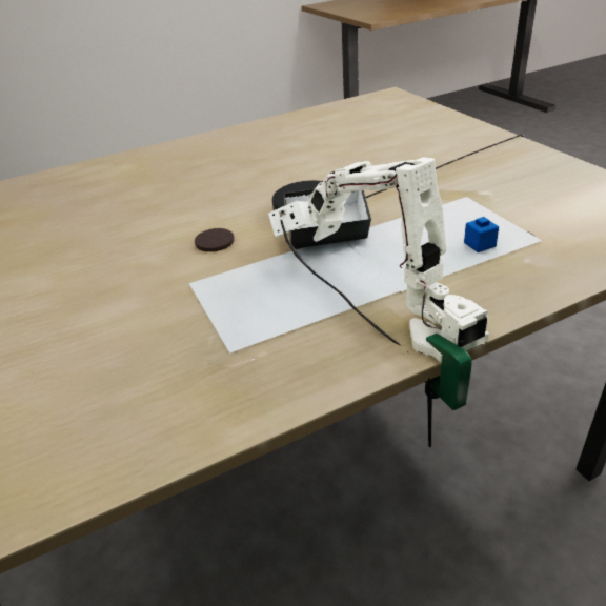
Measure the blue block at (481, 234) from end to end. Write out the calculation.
Real size ~ 6.1 cm
Opposite edges: (481, 216), (481, 251)
Size in the image = 251 - 216 = 35 px
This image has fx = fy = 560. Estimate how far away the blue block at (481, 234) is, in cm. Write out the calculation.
Depth = focal length * real size / size in the image = 560 * 6.1 / 35 = 97.6 cm
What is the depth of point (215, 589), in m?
1.310
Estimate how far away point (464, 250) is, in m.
1.008
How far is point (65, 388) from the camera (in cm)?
79.8
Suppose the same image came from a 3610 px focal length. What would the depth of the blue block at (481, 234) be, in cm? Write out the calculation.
Depth = focal length * real size / size in the image = 3610 * 6.1 / 35 = 629.2 cm
